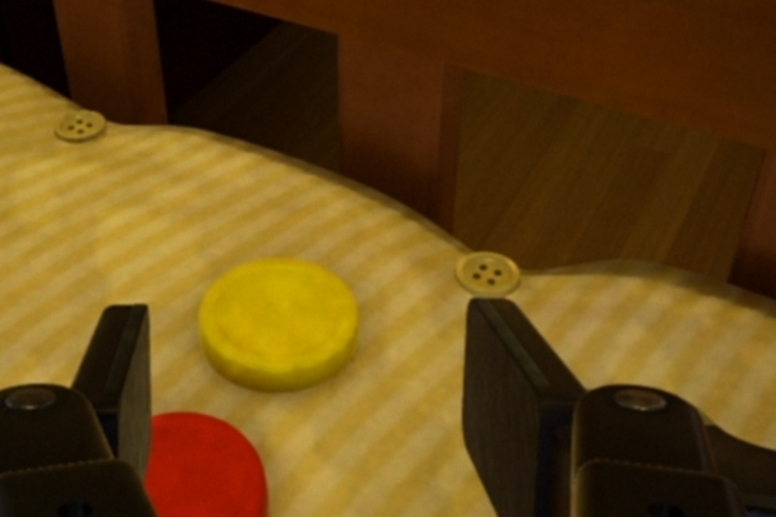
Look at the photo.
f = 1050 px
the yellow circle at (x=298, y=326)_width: 3.1 centimeters
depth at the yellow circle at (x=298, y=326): 20.6 centimeters
